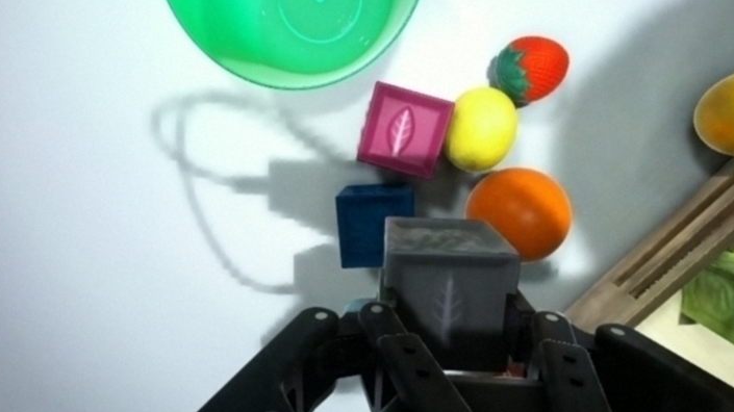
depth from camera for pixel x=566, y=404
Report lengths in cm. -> 7.6 cm
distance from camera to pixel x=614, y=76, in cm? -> 26.6 cm
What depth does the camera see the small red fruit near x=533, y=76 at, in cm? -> 23.3 cm
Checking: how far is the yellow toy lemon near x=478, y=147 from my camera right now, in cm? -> 23.4 cm
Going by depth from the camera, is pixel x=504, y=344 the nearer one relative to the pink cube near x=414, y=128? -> yes
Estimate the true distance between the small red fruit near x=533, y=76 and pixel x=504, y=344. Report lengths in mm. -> 179 mm
